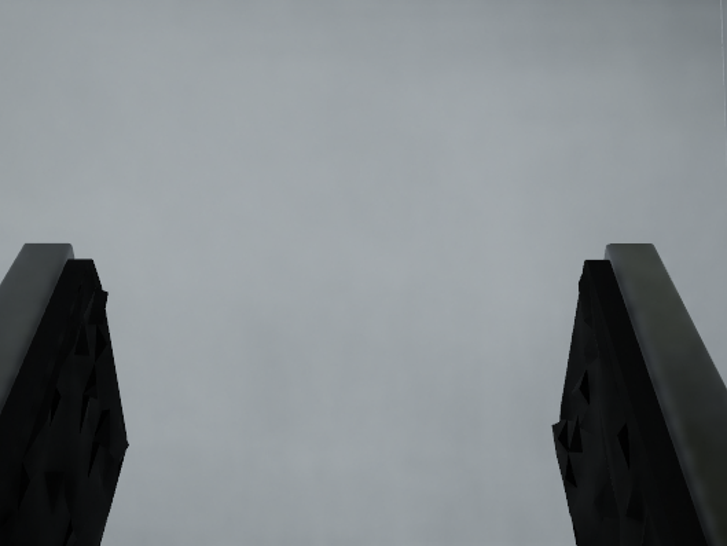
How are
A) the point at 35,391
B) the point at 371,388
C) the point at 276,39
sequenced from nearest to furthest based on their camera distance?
the point at 35,391 → the point at 276,39 → the point at 371,388

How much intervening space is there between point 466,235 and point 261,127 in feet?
0.136

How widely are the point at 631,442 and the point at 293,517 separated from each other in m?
0.140

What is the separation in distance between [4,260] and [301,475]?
2.69 inches

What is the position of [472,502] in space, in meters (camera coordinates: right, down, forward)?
(0.022, 0.045, 0.202)

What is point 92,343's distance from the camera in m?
0.086

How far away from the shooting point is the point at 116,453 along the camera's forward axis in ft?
0.304

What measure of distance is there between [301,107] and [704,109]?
7.1 centimetres

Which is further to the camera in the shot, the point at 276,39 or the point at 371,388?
the point at 371,388

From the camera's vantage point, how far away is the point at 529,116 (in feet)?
0.586

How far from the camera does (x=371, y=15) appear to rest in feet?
0.564

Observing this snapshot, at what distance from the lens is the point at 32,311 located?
79mm

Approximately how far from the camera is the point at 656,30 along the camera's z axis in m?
0.175

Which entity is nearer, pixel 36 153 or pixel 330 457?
pixel 36 153

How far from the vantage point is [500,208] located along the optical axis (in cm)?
18.4

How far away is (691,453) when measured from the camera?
66 millimetres

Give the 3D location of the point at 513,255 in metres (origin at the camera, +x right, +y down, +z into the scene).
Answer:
(0.027, -0.003, 0.186)

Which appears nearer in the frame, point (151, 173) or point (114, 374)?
point (114, 374)

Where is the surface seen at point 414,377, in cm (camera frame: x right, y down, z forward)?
(1.0, 2.0, 19.3)

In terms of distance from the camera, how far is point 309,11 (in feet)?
0.562

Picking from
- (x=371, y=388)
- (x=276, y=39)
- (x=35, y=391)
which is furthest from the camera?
(x=371, y=388)

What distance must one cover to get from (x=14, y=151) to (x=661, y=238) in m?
0.116
